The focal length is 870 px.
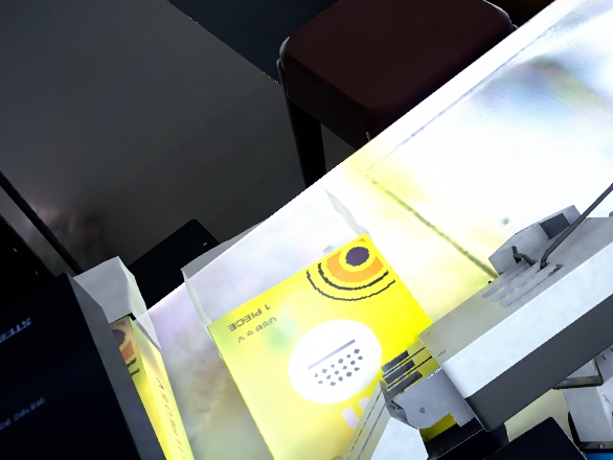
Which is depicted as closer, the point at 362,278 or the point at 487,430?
the point at 487,430

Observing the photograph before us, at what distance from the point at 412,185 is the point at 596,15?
9.80 inches

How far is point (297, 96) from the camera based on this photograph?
1402 millimetres

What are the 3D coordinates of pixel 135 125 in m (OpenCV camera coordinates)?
(-0.394, -0.242, 2.076)

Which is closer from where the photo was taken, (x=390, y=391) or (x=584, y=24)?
(x=390, y=391)

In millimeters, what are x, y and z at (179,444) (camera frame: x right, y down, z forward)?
(-85, 144, 593)

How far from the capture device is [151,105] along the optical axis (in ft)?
6.919

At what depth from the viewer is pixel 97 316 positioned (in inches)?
23.93

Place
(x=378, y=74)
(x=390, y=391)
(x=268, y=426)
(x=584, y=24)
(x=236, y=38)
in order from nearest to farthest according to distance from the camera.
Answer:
(x=390, y=391)
(x=268, y=426)
(x=584, y=24)
(x=378, y=74)
(x=236, y=38)

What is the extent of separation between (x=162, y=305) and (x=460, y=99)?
0.311 metres

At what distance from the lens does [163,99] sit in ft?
6.915

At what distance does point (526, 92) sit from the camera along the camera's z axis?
0.745 m

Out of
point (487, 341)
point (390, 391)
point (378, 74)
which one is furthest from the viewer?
point (378, 74)

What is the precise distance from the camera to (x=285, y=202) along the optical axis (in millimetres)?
1776

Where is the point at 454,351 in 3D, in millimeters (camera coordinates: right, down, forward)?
(65, 53, 376)

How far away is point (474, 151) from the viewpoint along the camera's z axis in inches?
28.33

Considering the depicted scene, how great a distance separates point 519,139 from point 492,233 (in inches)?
3.95

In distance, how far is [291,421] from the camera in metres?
0.545

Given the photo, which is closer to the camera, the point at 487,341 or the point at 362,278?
the point at 487,341

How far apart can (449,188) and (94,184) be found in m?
1.410

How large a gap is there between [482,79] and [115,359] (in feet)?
1.328

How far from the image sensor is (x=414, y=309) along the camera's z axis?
0.569 metres

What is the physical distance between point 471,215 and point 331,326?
16.7 cm
